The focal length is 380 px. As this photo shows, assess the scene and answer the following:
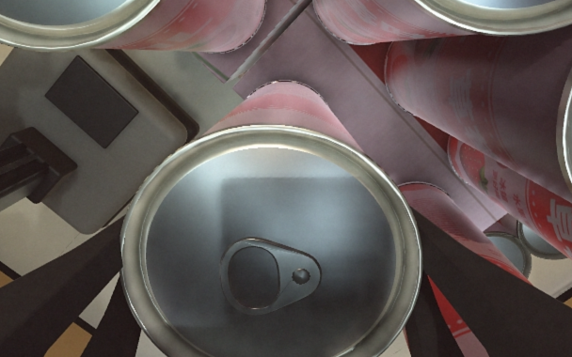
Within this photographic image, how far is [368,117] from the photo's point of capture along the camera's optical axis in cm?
31.6

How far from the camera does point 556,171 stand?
110 millimetres

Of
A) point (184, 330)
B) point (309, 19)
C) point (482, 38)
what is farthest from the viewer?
point (309, 19)

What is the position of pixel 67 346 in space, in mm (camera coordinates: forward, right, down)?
(1383, -795, 610)

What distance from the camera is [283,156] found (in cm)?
9.4

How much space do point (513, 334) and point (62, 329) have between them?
3.27 inches

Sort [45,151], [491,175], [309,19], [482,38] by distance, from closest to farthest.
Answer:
[482,38] < [491,175] < [309,19] < [45,151]

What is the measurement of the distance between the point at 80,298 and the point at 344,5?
0.149 m

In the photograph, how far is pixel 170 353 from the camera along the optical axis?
109mm

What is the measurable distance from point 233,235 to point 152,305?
0.036 metres

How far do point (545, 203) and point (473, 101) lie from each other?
0.277 feet

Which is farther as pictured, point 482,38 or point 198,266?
point 482,38

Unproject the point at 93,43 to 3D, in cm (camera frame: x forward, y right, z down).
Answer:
(9.3, -4.7, -3.3)

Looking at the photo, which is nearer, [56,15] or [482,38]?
[56,15]

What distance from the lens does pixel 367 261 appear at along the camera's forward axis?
10.1cm

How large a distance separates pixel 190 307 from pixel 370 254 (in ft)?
0.170

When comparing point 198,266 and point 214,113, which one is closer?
point 198,266

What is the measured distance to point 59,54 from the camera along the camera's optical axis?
96.0 centimetres

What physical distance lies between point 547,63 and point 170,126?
1004 mm

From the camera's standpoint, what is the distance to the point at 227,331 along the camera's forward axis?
0.354 feet

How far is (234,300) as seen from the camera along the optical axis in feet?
0.335

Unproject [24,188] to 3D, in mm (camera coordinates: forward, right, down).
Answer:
(912, -626, 23)

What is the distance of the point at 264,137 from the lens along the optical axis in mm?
95
